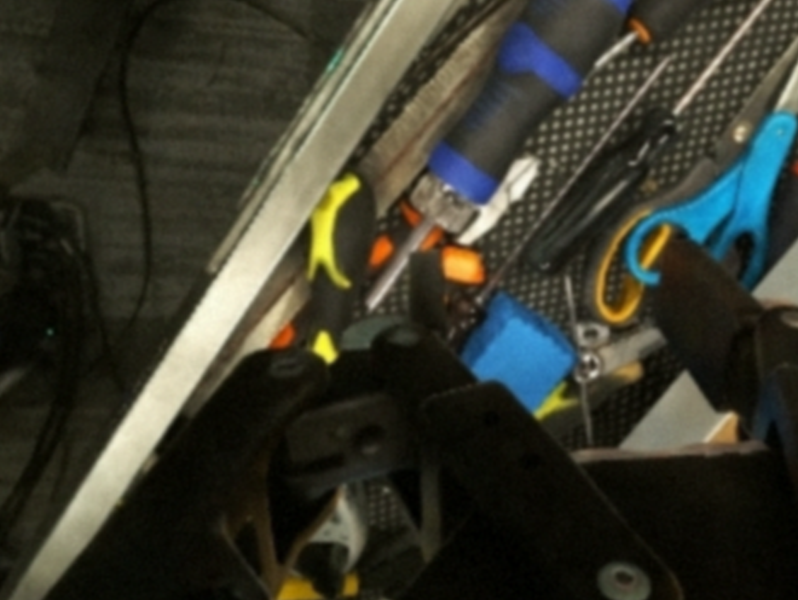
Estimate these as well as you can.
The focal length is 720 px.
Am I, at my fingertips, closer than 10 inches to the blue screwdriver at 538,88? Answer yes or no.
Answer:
Yes
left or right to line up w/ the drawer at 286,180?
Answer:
Left
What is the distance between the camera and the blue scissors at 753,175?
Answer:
13.7 inches
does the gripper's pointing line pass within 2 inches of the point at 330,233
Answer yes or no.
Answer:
No
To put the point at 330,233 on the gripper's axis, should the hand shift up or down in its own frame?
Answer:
Down
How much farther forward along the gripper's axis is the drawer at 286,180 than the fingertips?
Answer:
4.6 inches
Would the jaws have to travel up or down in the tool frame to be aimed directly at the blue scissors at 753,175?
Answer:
Down
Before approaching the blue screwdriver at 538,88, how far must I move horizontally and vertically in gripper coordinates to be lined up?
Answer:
Right: 0.9 inches; up: 0.7 inches
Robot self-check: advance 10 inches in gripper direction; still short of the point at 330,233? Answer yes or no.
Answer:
No
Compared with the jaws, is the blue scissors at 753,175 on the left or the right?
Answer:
Right
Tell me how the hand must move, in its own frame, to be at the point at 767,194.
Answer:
Right: 5.7 inches; down: 1.6 inches; forward: 7.0 inches
